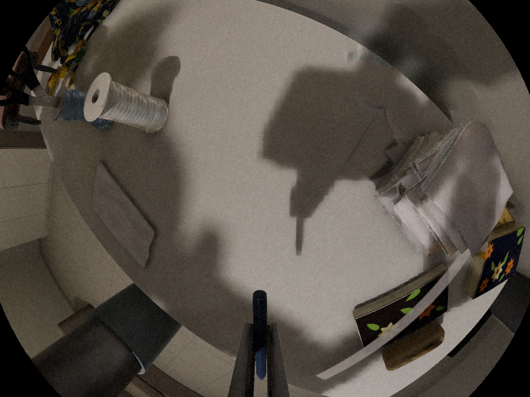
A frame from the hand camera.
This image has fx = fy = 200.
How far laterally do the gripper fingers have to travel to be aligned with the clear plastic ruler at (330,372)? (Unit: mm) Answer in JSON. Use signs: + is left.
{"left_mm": -109}

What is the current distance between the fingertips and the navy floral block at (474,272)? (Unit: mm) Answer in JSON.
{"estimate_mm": 335}

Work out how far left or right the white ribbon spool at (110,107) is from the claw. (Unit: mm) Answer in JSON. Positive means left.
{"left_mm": 152}

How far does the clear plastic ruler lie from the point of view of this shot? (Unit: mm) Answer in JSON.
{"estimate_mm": 214}

